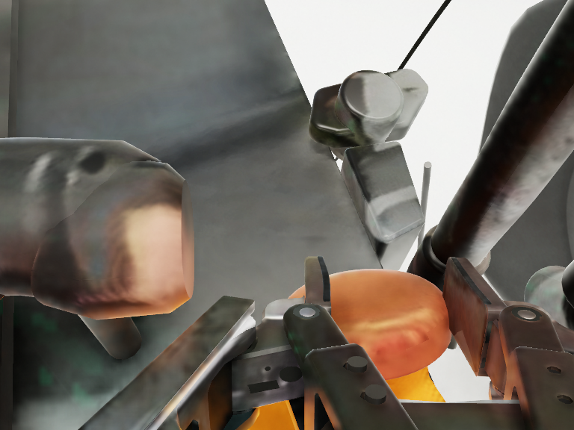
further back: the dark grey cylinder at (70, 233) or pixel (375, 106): Pixel (375, 106)
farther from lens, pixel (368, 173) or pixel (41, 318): Pixel (368, 173)
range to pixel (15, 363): 19cm
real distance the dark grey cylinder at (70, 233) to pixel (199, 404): 6cm
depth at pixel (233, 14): 33cm
